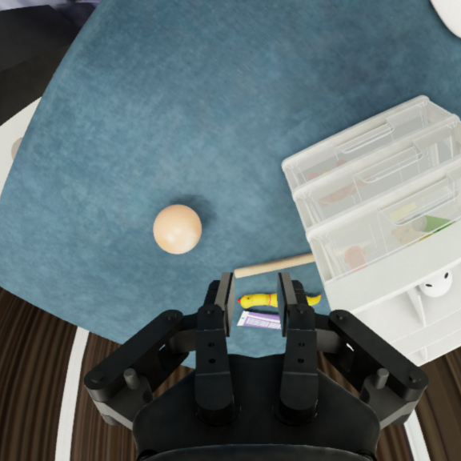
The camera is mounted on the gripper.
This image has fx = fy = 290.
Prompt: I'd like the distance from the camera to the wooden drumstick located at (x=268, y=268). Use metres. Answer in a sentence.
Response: Seen from the camera, the wooden drumstick located at (x=268, y=268) lies at a depth of 0.465 metres.

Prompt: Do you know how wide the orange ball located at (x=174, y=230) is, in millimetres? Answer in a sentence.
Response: The orange ball located at (x=174, y=230) is roughly 59 millimetres across.

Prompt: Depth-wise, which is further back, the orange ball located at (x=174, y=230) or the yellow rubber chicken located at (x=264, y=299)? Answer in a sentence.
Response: Seen from the camera, of the orange ball located at (x=174, y=230) and the yellow rubber chicken located at (x=264, y=299) the further one is the yellow rubber chicken.

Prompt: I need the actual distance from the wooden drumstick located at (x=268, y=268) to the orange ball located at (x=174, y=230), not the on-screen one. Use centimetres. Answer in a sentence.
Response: The estimated distance from the orange ball located at (x=174, y=230) to the wooden drumstick located at (x=268, y=268) is 18.5 centimetres.

